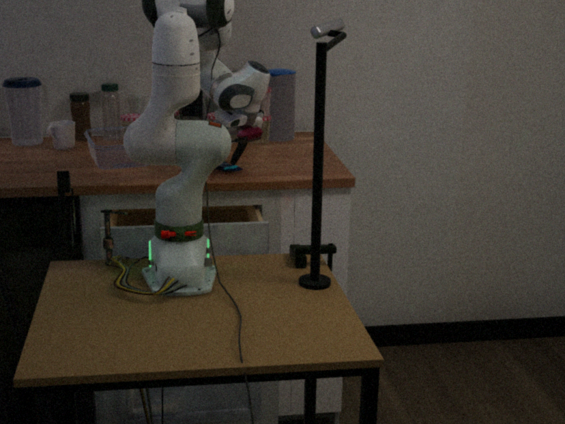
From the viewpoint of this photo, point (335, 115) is 2.95 m away.
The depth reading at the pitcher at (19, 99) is 2.61 m.
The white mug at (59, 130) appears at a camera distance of 2.60 m.
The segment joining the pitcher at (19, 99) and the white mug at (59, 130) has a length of 0.17 m.
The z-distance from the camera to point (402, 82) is 2.95 m.
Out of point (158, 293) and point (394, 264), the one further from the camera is point (394, 264).
